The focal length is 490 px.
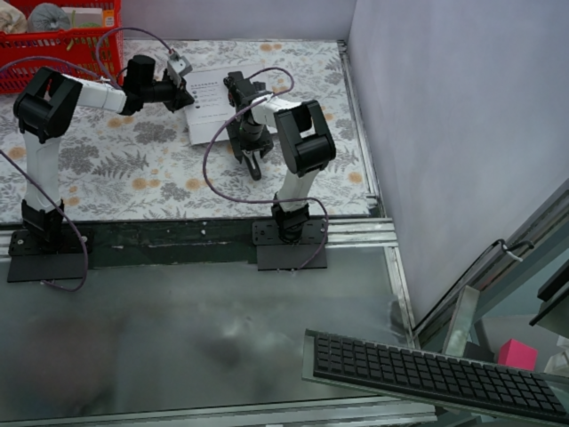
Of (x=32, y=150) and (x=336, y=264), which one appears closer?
(x=32, y=150)

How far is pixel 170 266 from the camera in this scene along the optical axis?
1237 mm

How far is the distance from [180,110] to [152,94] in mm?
223

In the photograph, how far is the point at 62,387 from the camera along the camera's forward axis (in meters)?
1.070

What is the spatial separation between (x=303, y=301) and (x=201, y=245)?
301 millimetres

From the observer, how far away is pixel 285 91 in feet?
3.621

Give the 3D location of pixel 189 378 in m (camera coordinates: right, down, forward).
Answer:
(-0.214, 0.372, 1.100)

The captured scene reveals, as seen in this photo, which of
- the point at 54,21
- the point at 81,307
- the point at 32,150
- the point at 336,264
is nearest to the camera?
the point at 32,150

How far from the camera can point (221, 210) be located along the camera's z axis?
1.328 m

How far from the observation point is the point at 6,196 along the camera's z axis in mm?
1300

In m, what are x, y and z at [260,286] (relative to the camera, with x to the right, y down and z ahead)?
(-0.062, 0.185, 1.227)

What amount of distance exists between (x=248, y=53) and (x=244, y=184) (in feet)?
1.761

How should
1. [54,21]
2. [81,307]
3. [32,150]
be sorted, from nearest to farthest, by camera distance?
[32,150] → [81,307] → [54,21]

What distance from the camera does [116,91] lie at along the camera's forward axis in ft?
3.780

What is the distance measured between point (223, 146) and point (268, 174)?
16.6 cm

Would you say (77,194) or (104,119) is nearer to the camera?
(77,194)

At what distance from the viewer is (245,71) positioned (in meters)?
1.521

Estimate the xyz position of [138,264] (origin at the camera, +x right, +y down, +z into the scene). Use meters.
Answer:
(-0.369, 0.129, 1.229)

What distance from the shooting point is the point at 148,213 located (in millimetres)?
1306

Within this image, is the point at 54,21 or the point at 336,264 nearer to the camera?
the point at 336,264

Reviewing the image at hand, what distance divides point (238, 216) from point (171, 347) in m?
0.383

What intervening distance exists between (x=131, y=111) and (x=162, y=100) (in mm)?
120

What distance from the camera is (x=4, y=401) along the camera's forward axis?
1046 mm
